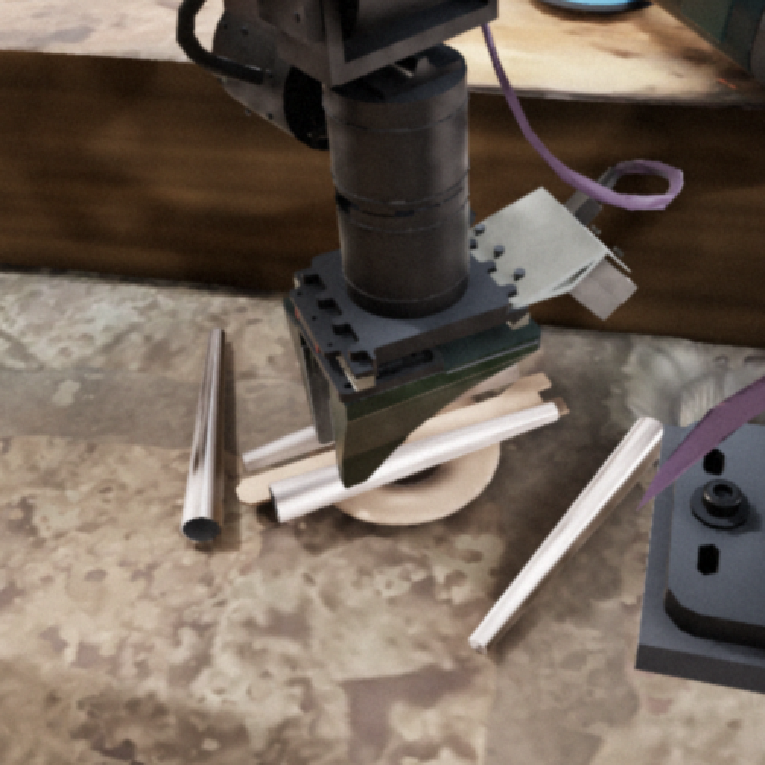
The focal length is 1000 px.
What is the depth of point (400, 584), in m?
0.489
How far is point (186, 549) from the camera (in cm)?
51.4
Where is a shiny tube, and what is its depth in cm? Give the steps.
Location: (318, 488)
Edge pixels: (272, 503), (557, 419)
Size in the image = √((557 - 272)² + (503 - 419)²) = 297 px
Actual size ≈ 15.9 cm
Distance = focal length · actual size / size in the image = 1000 · 15.9 / 297 = 53.5 cm
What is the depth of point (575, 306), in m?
0.603
